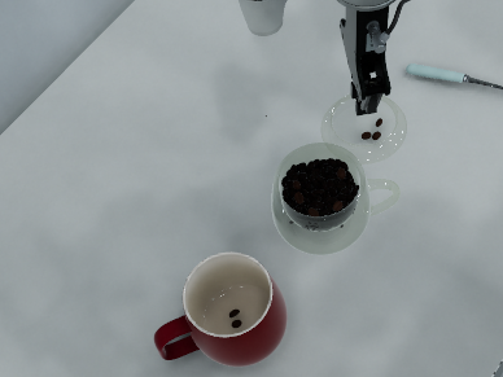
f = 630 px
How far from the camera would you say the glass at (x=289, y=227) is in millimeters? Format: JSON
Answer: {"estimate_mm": 591}
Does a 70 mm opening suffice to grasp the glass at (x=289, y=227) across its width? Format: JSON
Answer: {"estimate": false}
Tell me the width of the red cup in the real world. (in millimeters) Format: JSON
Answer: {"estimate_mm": 99}
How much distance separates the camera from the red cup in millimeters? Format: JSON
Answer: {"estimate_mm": 608}
